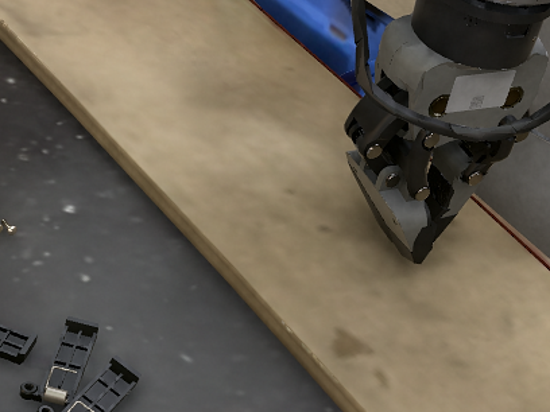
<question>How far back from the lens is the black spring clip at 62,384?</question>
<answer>642 mm.</answer>
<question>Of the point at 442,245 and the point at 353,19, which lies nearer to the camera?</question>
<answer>The point at 353,19.</answer>
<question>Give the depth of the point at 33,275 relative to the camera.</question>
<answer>695 mm.</answer>
